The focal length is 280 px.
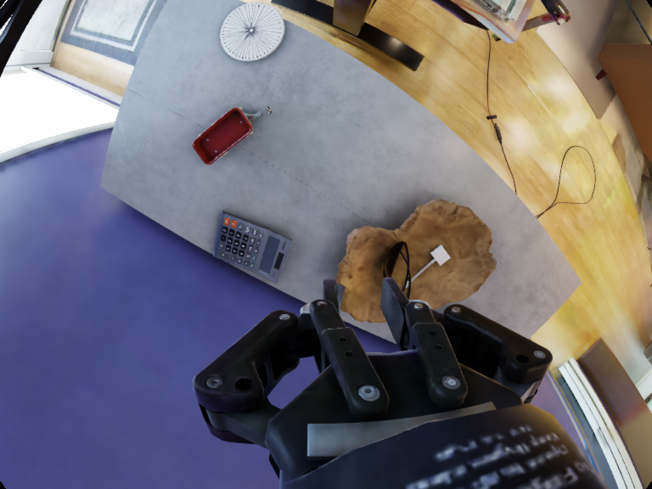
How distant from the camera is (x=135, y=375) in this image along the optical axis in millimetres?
286

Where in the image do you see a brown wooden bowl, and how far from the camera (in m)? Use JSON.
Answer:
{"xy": [450, 229], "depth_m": 0.467}

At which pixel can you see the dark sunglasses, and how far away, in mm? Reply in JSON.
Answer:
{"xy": [390, 266], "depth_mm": 476}

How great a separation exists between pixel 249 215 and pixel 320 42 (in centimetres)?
32.2

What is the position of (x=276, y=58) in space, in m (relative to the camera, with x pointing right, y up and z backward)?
(-0.077, 0.291, -0.361)

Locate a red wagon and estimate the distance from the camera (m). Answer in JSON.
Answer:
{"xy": [238, 125], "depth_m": 0.389}

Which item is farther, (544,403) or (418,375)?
(544,403)

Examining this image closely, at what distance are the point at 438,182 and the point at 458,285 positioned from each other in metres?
0.217

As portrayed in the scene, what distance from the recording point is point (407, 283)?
0.532 m

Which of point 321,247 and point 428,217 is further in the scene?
point 321,247

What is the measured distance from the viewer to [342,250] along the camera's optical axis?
52.2cm

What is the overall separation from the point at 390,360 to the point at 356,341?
15 mm

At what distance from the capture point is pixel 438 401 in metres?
0.067

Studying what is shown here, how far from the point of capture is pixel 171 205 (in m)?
0.478

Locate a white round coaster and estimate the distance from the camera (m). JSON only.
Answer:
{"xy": [259, 39], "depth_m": 0.339}

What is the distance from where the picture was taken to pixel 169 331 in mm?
377

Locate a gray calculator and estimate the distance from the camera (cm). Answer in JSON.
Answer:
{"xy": [258, 240], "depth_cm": 49.3}

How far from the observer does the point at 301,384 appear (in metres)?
0.439

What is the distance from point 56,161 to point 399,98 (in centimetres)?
83.1

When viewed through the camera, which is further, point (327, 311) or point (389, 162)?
point (389, 162)

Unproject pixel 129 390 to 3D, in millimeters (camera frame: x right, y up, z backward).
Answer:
(-258, -192, -264)

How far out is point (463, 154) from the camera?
1.409 feet
